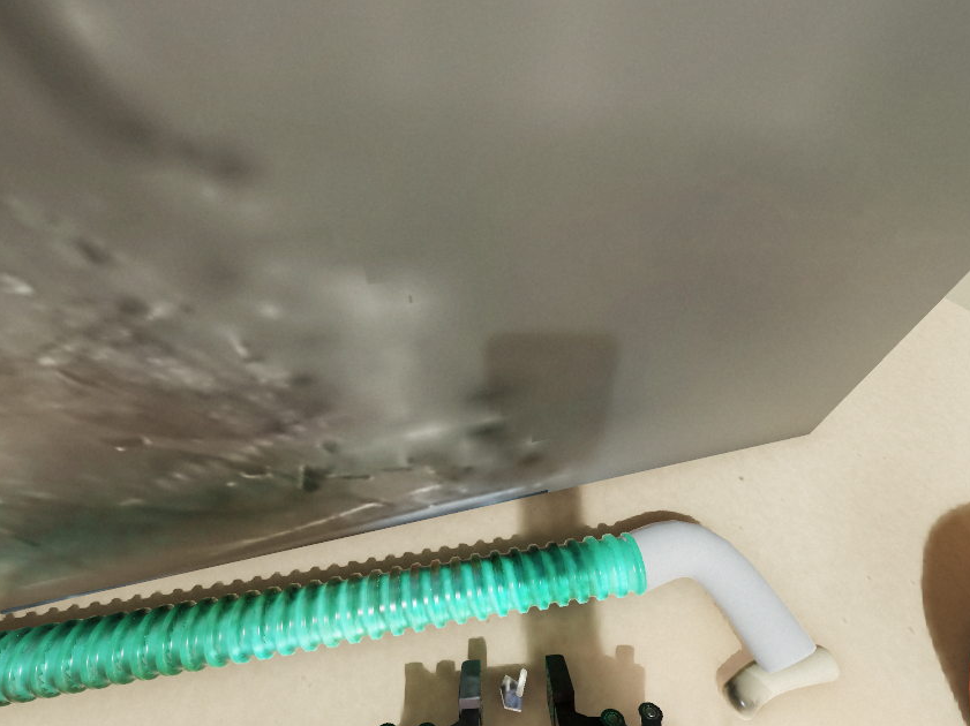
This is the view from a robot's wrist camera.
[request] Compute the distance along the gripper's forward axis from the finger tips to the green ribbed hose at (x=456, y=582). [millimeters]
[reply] 12 mm from the fingertips.
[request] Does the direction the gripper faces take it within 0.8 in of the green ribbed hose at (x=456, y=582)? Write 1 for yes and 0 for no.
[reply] 0
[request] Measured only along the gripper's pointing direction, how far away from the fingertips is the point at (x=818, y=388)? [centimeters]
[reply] Around 4.2 cm to go.
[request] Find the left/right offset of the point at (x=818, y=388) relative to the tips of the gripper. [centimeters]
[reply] It's 15.3 cm right.
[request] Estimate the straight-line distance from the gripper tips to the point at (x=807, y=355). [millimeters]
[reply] 179 mm from the fingertips.
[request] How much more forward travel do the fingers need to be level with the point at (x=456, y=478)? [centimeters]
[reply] That'd be 3.1 cm.
